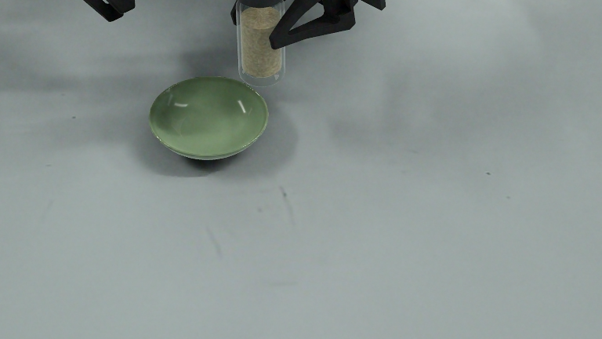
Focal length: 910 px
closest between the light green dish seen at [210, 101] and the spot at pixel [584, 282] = the spot at pixel [584, 282]
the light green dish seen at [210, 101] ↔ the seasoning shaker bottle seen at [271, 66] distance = 94 millimetres
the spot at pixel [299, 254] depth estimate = 690 millimetres
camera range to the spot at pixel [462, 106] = 816 millimetres
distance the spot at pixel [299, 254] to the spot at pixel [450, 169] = 157 millimetres
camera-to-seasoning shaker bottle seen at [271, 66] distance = 728 millimetres
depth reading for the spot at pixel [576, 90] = 835 millimetres
